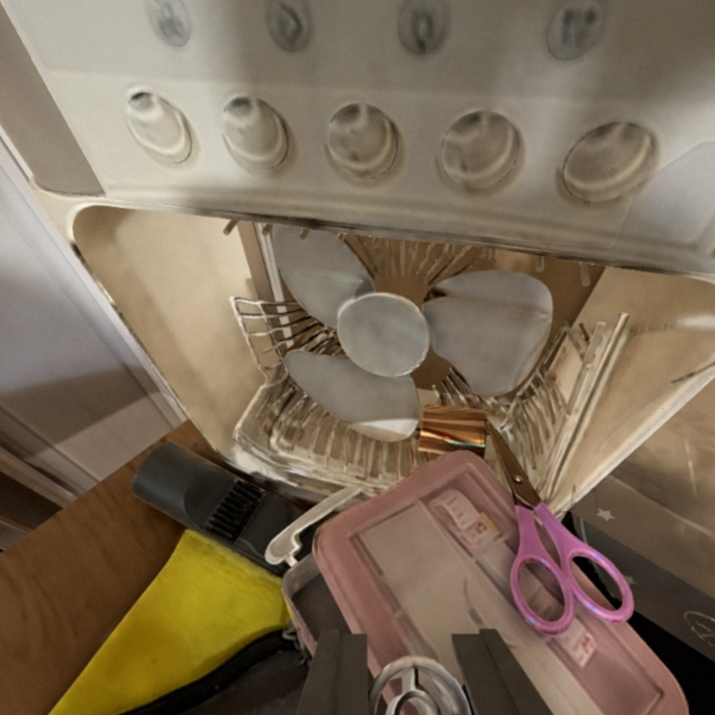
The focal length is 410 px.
1. what is distance of the grey vacuum nozzle seen at [211, 515] to the camera
A rough figure will do.
around 23 centimeters
2. Answer this for the image: the point at [521, 84] closer to the camera than the pink handled scissors seen at [516, 480]? Answer yes or no.
yes
3. am i right that the point at [127, 620] is further from camera than the thread spool seen at [441, 703]
Answer yes or no.
yes
4. Has the point at [484, 691] got more than 14 centimeters of space between it and the camera? Answer yes or no.
no
5. How much farther from the viewer is the point at [243, 662] than the point at [599, 54]? A rough figure will do.
around 14 centimeters
